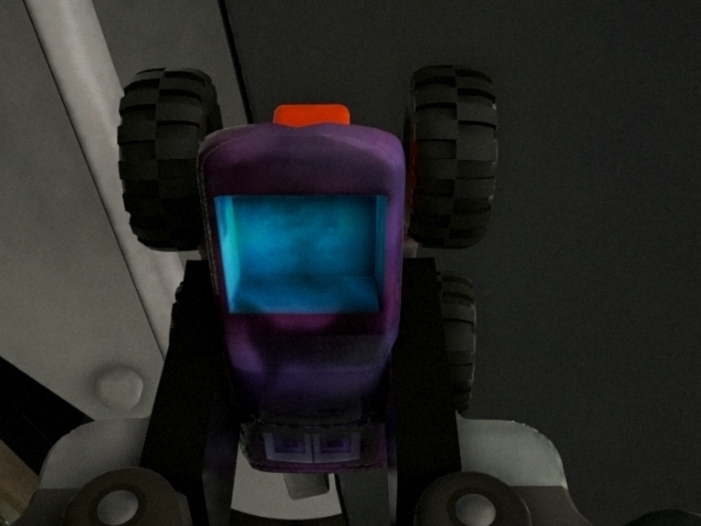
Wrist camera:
Nearer to camera: the point at (73, 224), or the point at (437, 106)?

point at (437, 106)

whats closer to the camera the point at (413, 459) or the point at (681, 121)

point at (413, 459)

Work out how far the point at (456, 332) is from the camera's viewpoint. Measure in cm. Digits only.

14.0

